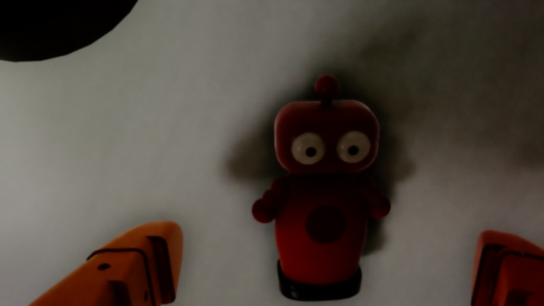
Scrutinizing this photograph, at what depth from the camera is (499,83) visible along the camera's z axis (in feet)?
0.274

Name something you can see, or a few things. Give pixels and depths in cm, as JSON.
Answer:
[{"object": "red minifigure", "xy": [316, 159], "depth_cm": 6.8}]

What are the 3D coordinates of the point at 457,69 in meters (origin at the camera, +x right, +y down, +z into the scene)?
(0.035, -0.016, 0.082)

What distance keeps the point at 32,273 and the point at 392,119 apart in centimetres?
8.1

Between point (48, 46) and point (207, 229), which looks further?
point (207, 229)

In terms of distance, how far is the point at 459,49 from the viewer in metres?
0.081

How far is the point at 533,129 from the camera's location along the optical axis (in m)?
0.087

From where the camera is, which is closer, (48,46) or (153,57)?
(48,46)

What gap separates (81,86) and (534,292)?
7.7 cm

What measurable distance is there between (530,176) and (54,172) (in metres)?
0.096

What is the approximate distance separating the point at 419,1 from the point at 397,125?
2.3cm

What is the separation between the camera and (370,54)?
3.17 inches

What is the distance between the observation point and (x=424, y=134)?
8.6cm

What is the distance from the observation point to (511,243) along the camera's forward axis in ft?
0.201

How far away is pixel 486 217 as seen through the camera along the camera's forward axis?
0.305ft

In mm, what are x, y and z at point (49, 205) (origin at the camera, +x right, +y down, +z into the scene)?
(-45, 11, 87)

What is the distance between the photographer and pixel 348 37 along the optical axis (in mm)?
79
